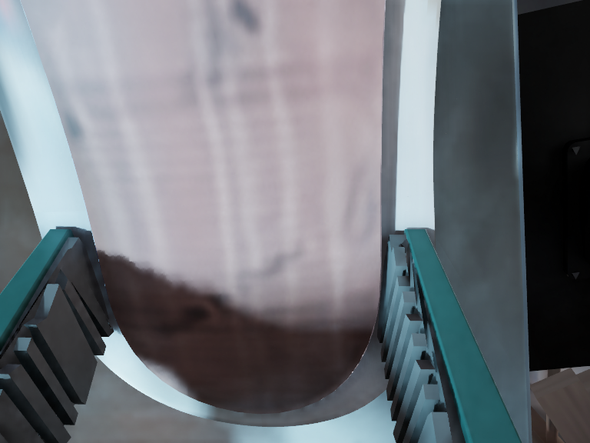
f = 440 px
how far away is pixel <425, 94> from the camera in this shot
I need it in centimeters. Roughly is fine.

7 centimeters

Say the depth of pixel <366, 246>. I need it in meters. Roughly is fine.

0.08 meters

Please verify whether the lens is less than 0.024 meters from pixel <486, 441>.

no

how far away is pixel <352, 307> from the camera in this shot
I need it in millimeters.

87 millimeters

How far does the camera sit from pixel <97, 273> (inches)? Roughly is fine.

4 inches

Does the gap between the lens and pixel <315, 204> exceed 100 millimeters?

no

